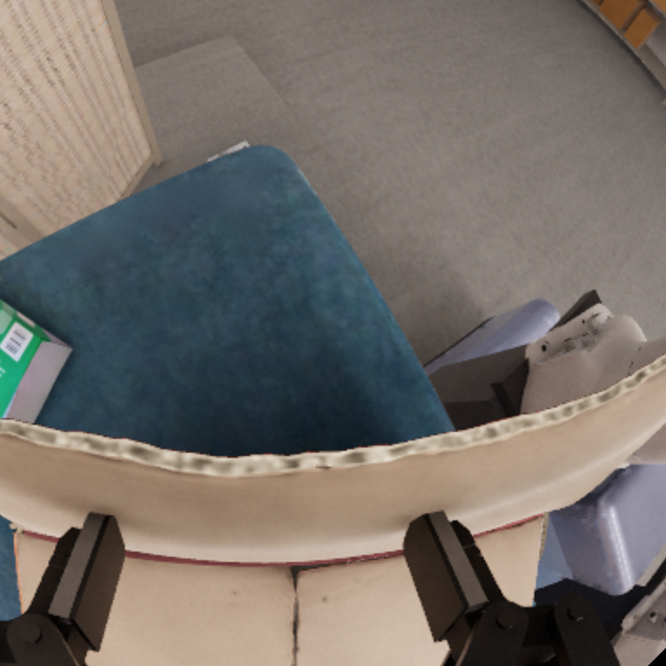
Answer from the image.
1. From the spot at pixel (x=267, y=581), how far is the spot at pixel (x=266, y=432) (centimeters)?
18.3 centimetres
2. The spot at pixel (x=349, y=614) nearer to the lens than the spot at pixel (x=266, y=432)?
yes
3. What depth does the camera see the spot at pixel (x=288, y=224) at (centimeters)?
40.9 centimetres
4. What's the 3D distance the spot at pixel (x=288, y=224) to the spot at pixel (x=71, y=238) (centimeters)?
24.1 centimetres
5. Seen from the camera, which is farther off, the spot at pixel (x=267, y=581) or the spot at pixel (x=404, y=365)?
the spot at pixel (x=404, y=365)
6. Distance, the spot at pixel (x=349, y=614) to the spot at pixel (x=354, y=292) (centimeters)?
29.7 centimetres
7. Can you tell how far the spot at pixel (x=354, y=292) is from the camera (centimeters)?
41.1 centimetres
